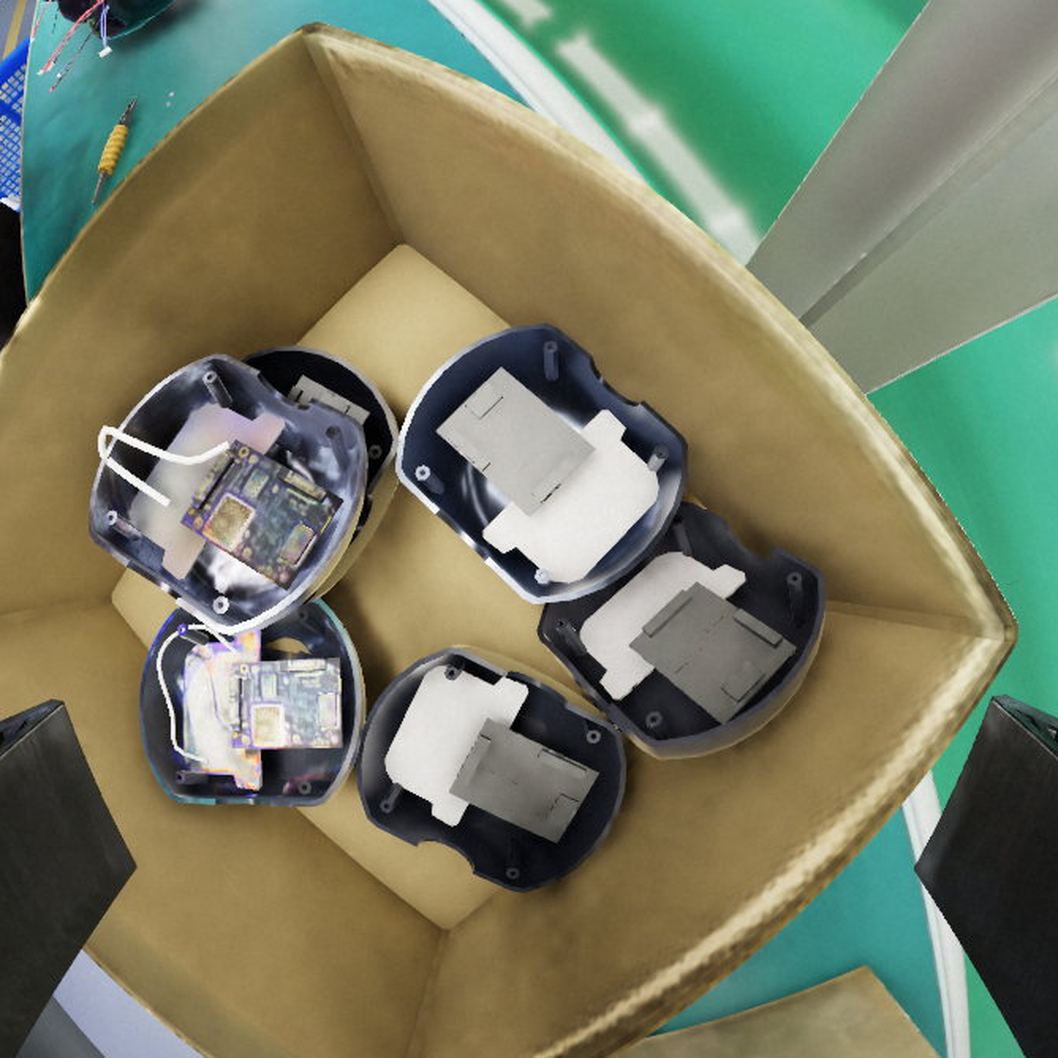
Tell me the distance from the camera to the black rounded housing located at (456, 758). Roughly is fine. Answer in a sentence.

The camera is separated from the black rounded housing located at (456, 758) by 10 inches.

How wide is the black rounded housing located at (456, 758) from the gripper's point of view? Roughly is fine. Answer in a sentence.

From the image, the width of the black rounded housing located at (456, 758) is estimated at 4 inches.

